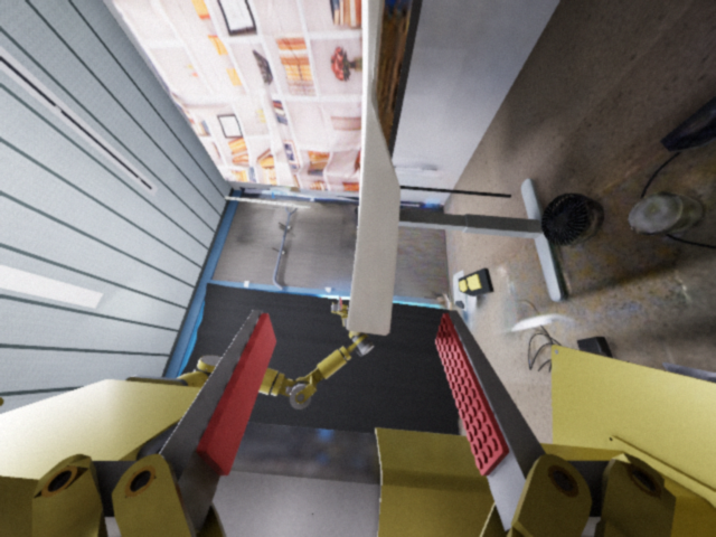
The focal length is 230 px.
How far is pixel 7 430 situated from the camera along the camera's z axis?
14.59 inches

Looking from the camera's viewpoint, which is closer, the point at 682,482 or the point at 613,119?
the point at 682,482

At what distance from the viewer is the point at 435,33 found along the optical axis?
129.6 centimetres

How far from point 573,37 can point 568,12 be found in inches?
6.18

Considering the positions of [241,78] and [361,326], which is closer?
[361,326]

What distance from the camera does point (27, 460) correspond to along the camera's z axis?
12.43 inches

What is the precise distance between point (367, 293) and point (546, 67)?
1.795 metres

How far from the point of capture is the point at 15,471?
29.7cm

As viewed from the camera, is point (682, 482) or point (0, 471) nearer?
point (0, 471)

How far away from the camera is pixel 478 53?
53.56 inches

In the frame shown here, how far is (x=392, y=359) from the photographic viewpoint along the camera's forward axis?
195.3cm

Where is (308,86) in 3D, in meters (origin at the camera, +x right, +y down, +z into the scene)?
(-0.196, -0.714, 0.914)

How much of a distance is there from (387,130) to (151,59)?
119.3 centimetres

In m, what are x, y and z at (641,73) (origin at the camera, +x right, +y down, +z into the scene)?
(0.934, -0.643, 0.767)

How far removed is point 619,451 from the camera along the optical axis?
0.477 metres

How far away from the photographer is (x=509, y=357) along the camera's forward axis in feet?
4.246

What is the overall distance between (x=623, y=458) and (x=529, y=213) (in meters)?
1.425
